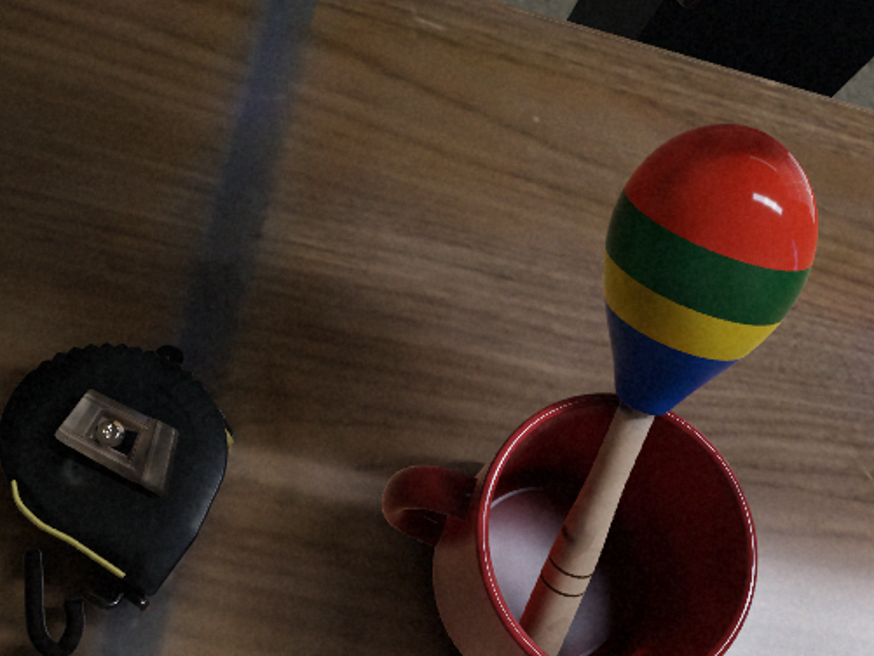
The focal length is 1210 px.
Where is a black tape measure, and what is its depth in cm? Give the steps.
Location: (136, 482)
Edge pixels: (21, 382), (212, 503)
Apparent size = √((212 - 21)² + (503 - 382)²) = 226 px
True size ≈ 7.1 cm
Depth = focal length × true size / apparent size = 1210 × 7.1 / 226 = 38.0 cm
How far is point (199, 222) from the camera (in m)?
0.446
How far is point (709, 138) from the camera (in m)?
0.331
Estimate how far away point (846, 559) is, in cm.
46.2
